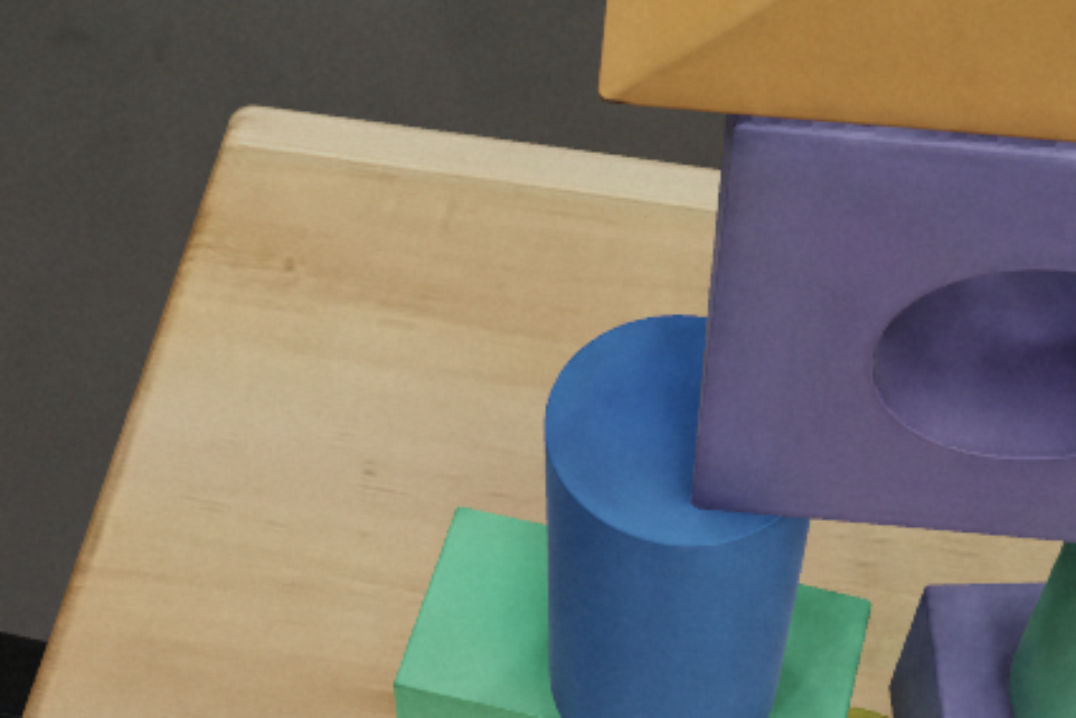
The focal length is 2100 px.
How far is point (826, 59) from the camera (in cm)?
20.4
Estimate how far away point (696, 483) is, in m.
0.272
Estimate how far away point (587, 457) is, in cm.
28.1
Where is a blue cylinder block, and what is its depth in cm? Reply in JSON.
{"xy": [663, 643], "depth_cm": 30.0}
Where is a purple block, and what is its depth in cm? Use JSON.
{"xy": [930, 326], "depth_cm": 26.6}
